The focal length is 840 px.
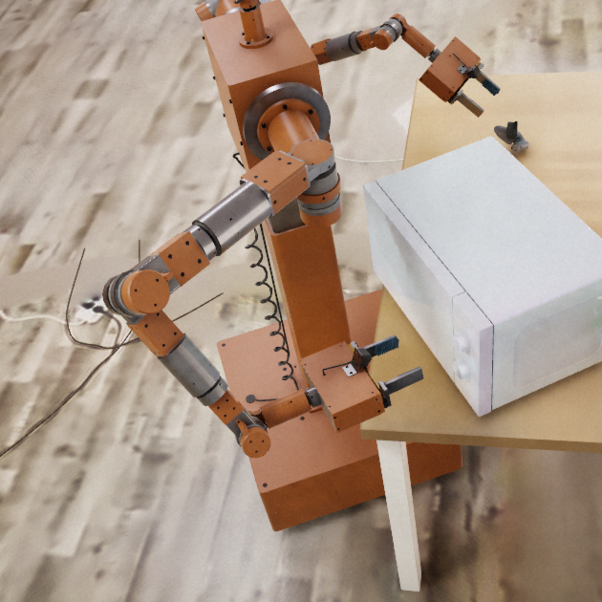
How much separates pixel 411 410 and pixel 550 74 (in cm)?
121.1

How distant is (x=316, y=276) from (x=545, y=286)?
0.653 m

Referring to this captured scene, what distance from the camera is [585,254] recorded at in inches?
59.04

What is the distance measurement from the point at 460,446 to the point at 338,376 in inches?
38.51

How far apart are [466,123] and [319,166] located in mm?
1027

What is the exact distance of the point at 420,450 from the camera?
2.231 meters

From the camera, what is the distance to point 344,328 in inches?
84.14

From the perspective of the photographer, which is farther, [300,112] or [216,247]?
[300,112]

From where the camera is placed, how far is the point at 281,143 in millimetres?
1481

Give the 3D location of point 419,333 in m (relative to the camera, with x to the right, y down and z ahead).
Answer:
(0.251, 0.070, 1.781)

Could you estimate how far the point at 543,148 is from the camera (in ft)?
7.015

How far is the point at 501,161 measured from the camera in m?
1.714

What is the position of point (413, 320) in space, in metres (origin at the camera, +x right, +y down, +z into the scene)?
(0.236, 0.041, 1.760)

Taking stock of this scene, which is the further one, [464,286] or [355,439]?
[355,439]

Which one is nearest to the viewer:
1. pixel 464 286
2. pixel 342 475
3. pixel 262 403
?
pixel 464 286

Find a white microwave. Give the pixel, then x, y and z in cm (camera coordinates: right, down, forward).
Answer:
(496, 267), at (35.2, -6.1, 151.2)

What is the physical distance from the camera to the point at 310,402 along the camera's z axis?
1402 mm

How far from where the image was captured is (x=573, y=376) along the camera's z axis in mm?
1643
